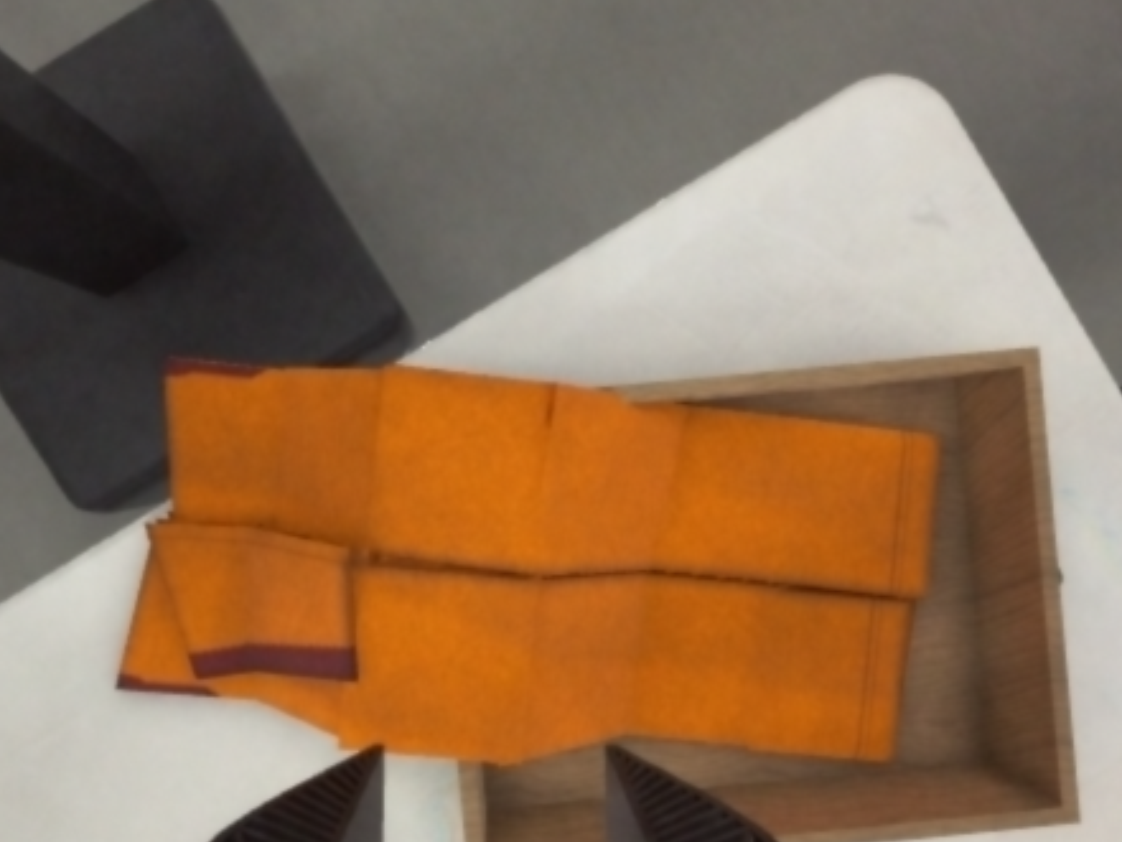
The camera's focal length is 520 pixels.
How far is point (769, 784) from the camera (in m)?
0.263
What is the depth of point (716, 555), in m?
0.252
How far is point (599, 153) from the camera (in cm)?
101.7
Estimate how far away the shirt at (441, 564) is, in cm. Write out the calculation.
Actual size ≈ 37.8 cm
Opposite edges: (145, 531), (913, 618)
Apparent size = √((913 − 145)² + (618 − 531)²) = 773 px
Distance = focal length × actual size ÷ apparent size = 520 × 37.8 ÷ 773 = 25.4 cm
